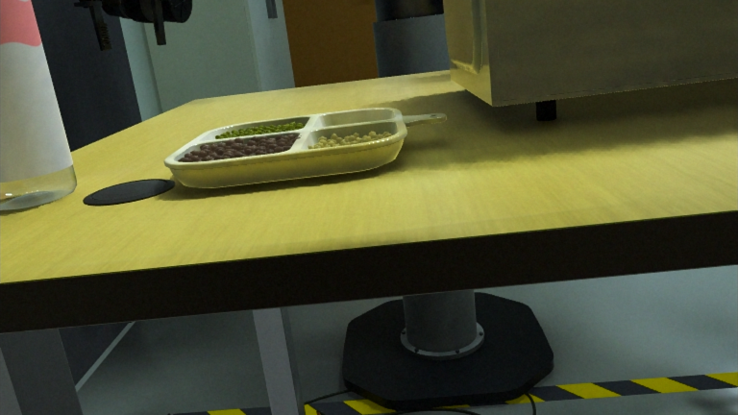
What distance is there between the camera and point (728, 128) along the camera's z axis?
400 millimetres

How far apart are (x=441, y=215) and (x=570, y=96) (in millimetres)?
222

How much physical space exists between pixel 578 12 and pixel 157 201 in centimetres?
32.1

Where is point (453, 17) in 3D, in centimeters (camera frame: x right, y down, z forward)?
(8.1, -18.4, 60.1)

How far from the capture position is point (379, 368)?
1492 mm

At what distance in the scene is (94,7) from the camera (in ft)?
3.01

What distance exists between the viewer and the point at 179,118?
81.6 cm

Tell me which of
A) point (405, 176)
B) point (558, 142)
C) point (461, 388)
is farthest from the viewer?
point (461, 388)

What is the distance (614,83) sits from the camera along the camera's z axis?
463mm

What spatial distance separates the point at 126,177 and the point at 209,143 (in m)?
0.07

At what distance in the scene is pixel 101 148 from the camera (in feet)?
2.10

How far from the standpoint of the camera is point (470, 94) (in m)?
0.70

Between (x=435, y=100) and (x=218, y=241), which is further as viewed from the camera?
(x=435, y=100)

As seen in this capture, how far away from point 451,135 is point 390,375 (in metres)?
1.07

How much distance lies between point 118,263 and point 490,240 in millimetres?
169

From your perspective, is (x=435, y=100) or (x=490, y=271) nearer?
(x=490, y=271)

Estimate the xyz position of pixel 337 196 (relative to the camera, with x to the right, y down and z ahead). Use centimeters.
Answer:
(-1.8, -0.6, 35.3)

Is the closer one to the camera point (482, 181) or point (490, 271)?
point (490, 271)

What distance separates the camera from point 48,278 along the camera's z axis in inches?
10.94

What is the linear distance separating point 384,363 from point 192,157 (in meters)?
1.18

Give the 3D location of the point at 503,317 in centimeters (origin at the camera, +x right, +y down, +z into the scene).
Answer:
(35.9, 29.5, 166.2)

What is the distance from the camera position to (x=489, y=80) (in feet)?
1.53

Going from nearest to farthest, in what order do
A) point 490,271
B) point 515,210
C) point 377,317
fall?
point 490,271 → point 515,210 → point 377,317
